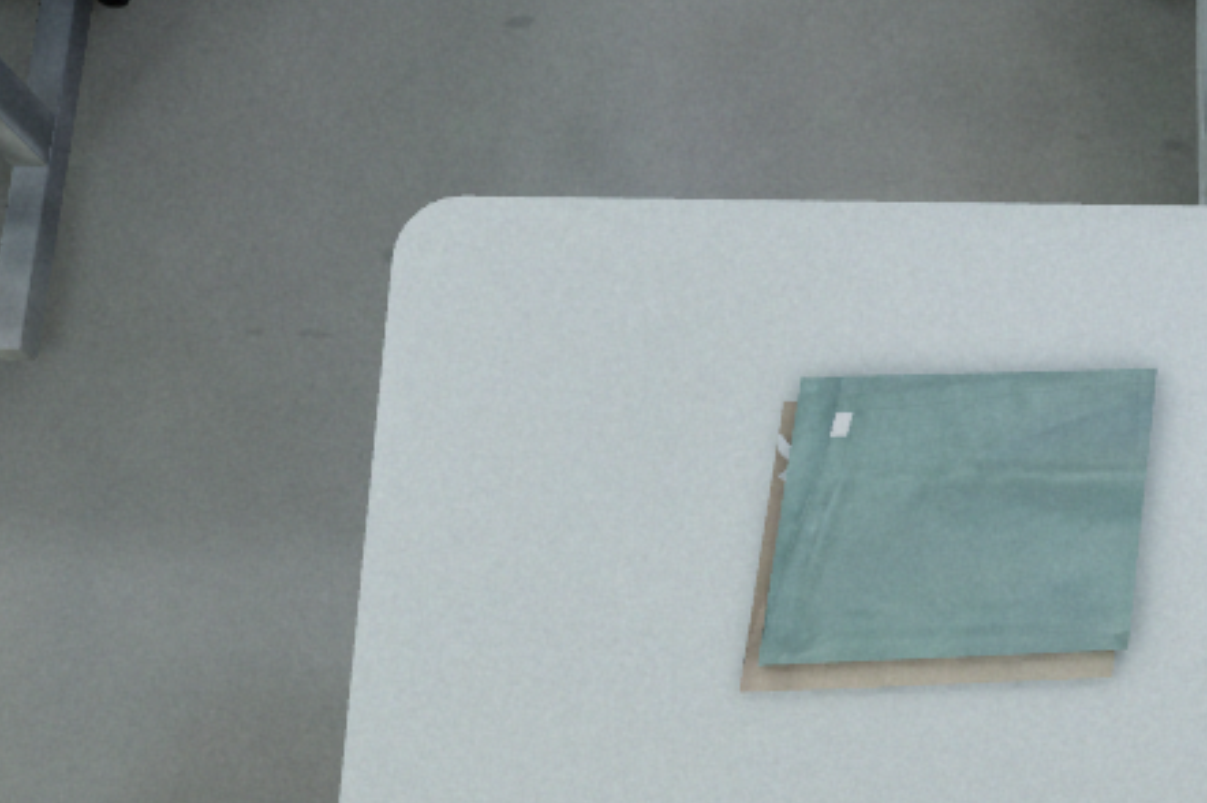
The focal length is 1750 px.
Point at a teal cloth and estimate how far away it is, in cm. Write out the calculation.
Location: (929, 462)
Edges: (778, 521), (1141, 512)
Size in pixels = sqrt((1141 - 778)**2 + (521 - 512)**2) = 363 px
Real size ~ 22.1 cm
Distance from the camera = focal length * real size / size in pixels = 1750 * 22.1 / 363 = 106.5 cm
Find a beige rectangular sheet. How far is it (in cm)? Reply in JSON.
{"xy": [927, 670], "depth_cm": 106.8}
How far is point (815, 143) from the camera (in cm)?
210.6
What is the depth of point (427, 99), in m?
2.180
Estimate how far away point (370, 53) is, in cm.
220.3
